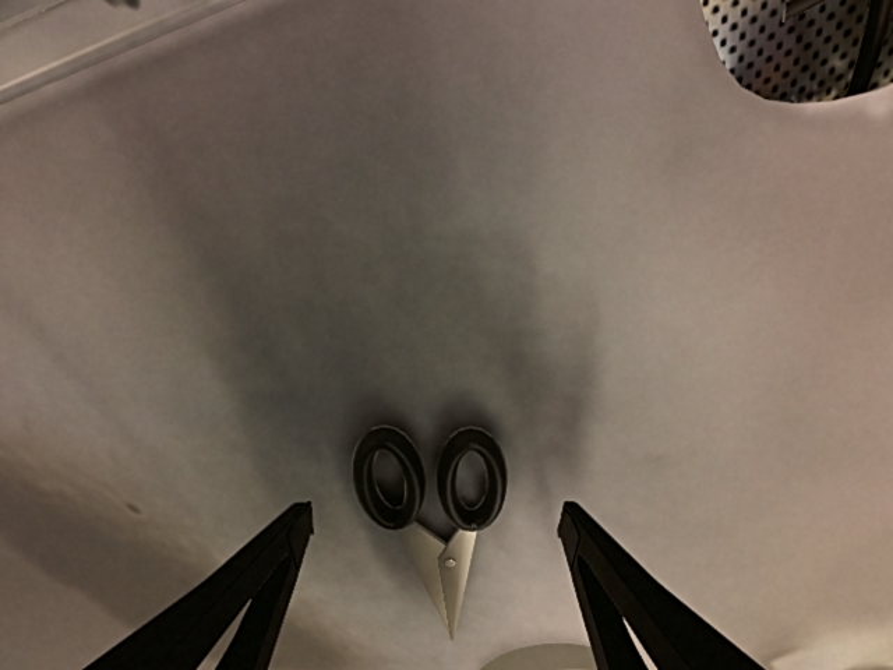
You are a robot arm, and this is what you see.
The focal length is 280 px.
the point at (x=699, y=205) lateral displacement from the gripper axis = right by 8.2 centimeters
lateral and vertical fingertip move to the point at (x=334, y=307) = left by 3.6 centimeters, up by 7.3 centimeters
planar TCP move to the point at (x=596, y=342) = right by 5.9 centimeters, up by 5.9 centimeters
forward distance from fingertips along the gripper's pointing direction to the scissors seen at (x=438, y=567) = 1.7 centimeters
tool tip to the point at (x=334, y=307) along axis = 2.3 centimeters
the point at (x=699, y=205) along-axis distance ahead of gripper = 2.3 centimeters
